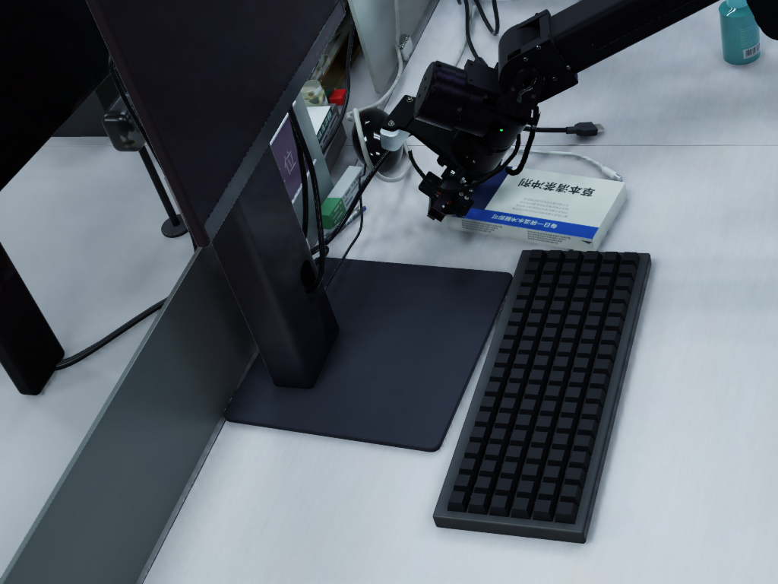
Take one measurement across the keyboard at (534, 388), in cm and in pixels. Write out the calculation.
Physical size ≈ 14.4 cm
Edges: (480, 375), (617, 408)
Size in the image = sqrt((617 - 480)^2 + (408 - 375)^2) = 141 px
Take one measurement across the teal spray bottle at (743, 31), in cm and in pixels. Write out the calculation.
Physical size ≈ 4.6 cm
Edges: (720, 33), (759, 30)
Size in the image = sqrt((759 - 720)^2 + (33 - 30)^2) = 39 px
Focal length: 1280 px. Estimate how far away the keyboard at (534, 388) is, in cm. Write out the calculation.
Depth = focal length * physical size / size in the image = 1280 * 14.4 / 141 = 130.7 cm
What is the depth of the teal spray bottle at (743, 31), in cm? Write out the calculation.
Depth = focal length * physical size / size in the image = 1280 * 4.6 / 39 = 151.0 cm
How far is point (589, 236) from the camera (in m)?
1.378
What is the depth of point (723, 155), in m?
1.455
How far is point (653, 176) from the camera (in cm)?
145.9
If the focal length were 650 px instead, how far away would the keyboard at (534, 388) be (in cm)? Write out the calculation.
Depth = focal length * physical size / size in the image = 650 * 14.4 / 141 = 66.4 cm
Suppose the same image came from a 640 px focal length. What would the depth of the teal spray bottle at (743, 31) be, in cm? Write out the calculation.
Depth = focal length * physical size / size in the image = 640 * 4.6 / 39 = 75.5 cm
